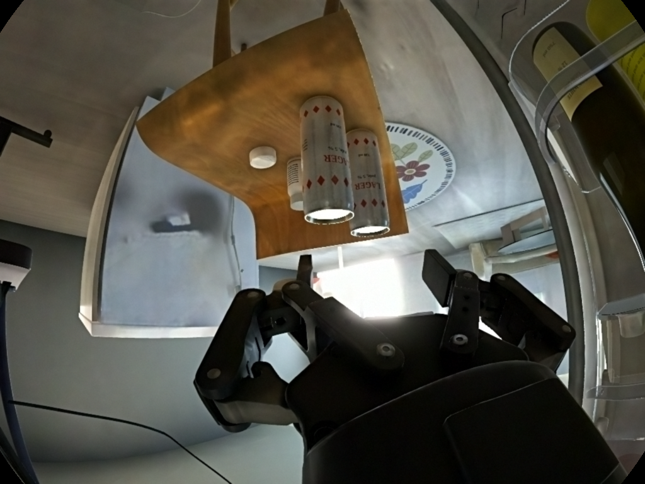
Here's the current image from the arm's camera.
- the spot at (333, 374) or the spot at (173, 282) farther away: the spot at (173, 282)
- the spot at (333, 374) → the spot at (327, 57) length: 29.5 centimeters
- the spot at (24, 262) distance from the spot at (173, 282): 67.1 centimeters
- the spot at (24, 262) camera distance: 11.9 centimeters
